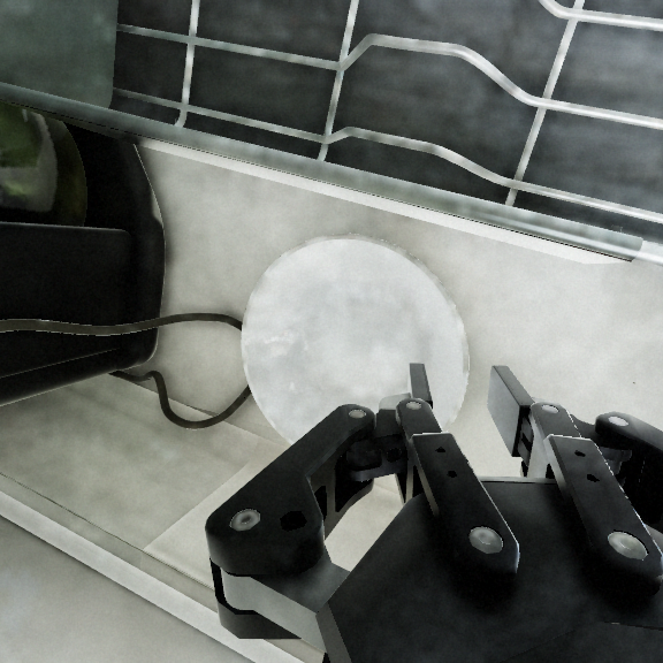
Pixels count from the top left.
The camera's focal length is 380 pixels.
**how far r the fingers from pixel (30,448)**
From the end effector fingertips to pixel (30,448) it is 27.9cm.

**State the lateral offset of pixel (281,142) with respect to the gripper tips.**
Centering the tool tip on pixel (281,142) calls for a sideways translation of 8.8cm left.

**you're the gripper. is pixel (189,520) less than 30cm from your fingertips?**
Yep.

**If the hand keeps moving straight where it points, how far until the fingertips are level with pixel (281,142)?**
The along-axis distance from the fingertips to pixel (281,142) works out to 6.7cm.

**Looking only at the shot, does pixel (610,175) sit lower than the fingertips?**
Nope.

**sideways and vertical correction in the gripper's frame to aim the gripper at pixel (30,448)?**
The in-plane displacement from the gripper axis to pixel (30,448) amounts to 26.4cm left and 7.4cm down.

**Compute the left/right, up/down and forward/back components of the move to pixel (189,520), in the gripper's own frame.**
Measured from the fingertips in gripper coordinates, pixel (189,520) lies 14.6cm left, 9.9cm down and 2.0cm forward.

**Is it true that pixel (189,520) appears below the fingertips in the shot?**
Yep.

